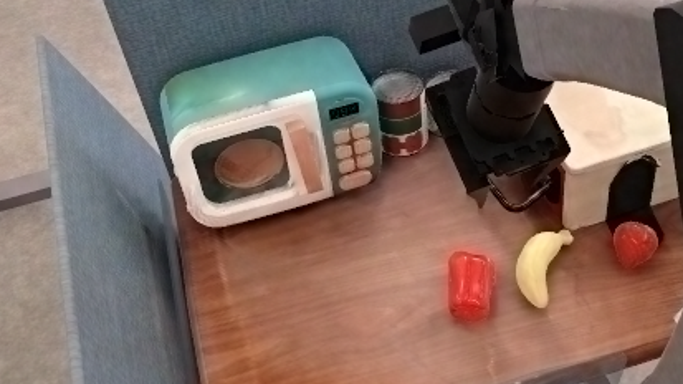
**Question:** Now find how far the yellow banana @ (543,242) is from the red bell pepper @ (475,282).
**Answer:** ~8.9 cm

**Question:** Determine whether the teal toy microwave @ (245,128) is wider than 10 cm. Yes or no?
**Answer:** Yes

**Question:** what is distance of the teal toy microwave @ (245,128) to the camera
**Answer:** ~81.5 cm

